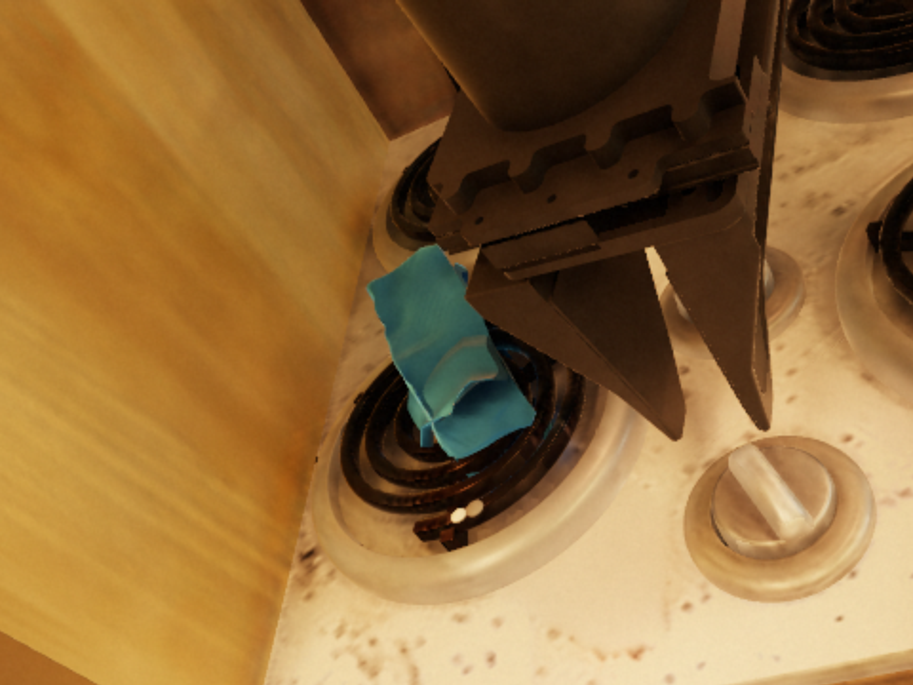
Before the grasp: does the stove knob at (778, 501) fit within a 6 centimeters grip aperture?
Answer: Yes
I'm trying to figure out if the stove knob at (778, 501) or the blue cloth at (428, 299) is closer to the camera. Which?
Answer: The stove knob
